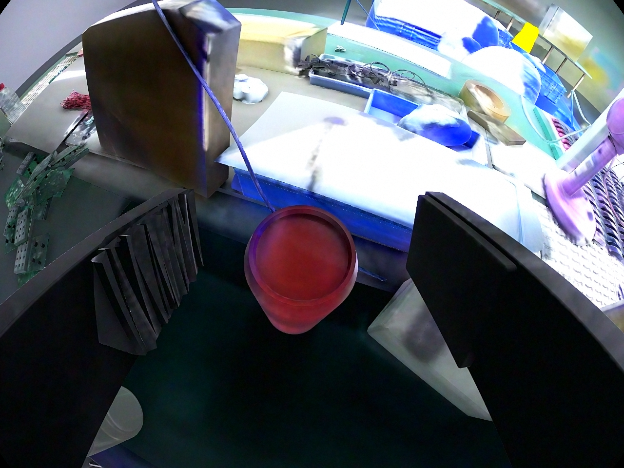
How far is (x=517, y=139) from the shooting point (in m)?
0.395

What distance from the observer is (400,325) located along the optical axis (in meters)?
0.210

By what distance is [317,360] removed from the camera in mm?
240

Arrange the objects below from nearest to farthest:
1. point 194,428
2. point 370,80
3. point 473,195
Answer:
point 194,428 < point 473,195 < point 370,80

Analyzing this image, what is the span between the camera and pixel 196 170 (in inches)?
10.21

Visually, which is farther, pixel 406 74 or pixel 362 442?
pixel 406 74

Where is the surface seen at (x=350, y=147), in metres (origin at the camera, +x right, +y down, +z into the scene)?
(0.041, -0.091, 0.266)

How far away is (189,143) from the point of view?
0.236m

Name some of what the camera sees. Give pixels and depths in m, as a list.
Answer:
- cord (165,22): 0.142 m
- red can (287,271): 0.116 m

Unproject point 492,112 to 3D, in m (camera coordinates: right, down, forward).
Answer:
(0.367, -0.246, 0.407)

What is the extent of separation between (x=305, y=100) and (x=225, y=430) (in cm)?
38.0

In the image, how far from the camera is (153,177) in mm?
310

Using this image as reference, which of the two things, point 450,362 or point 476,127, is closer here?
point 450,362

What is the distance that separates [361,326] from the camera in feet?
0.849

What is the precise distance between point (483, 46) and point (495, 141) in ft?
2.765

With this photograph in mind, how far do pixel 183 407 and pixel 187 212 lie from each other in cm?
24.1

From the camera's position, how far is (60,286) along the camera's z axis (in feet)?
0.092

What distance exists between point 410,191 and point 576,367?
0.810 feet
